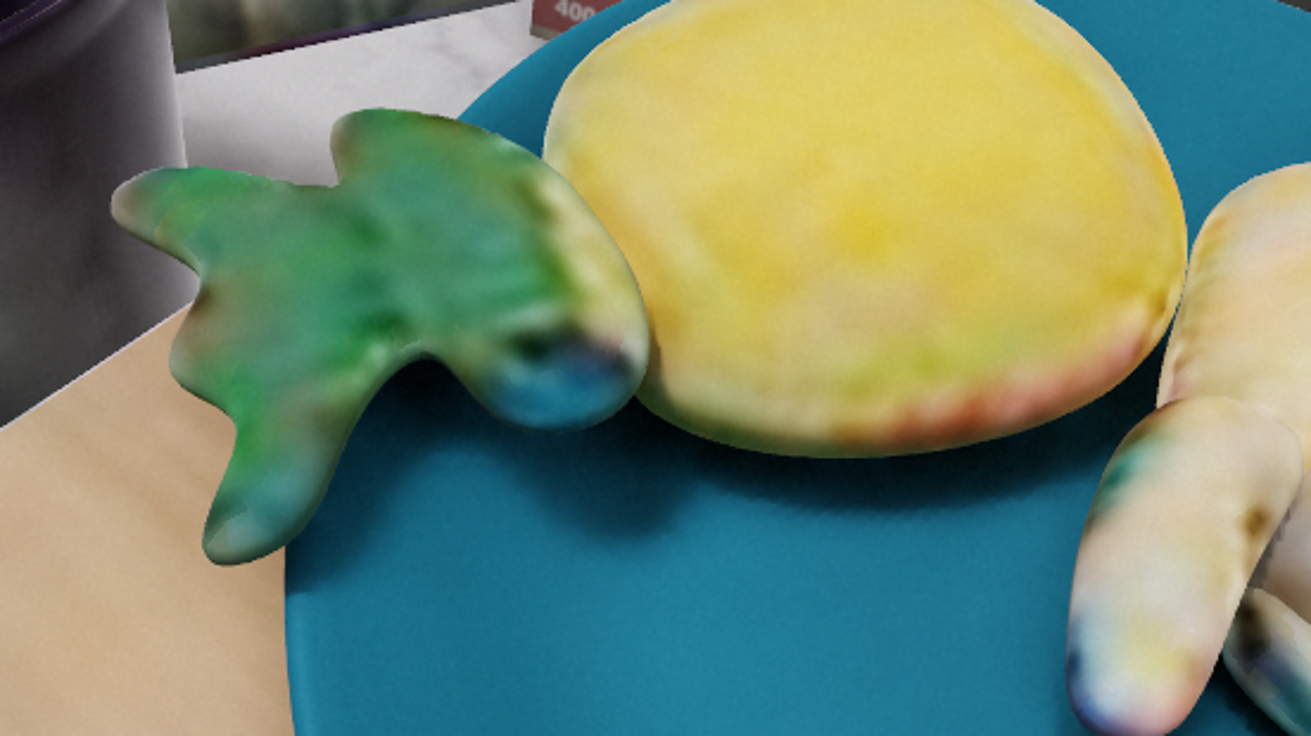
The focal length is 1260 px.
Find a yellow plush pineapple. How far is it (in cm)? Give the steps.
Pixel: (953, 293)
Edge pixels: (183, 389), (1151, 128)
Apparent size = √((1151 - 183)² + (389 - 128)²) = 1003 px
True size ≈ 13.1 cm
Depth = focal length · true size / apparent size = 1260 · 13.1 / 1003 = 16.5 cm
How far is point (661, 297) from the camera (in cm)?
15.3
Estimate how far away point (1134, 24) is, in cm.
25.1
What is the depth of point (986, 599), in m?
0.17
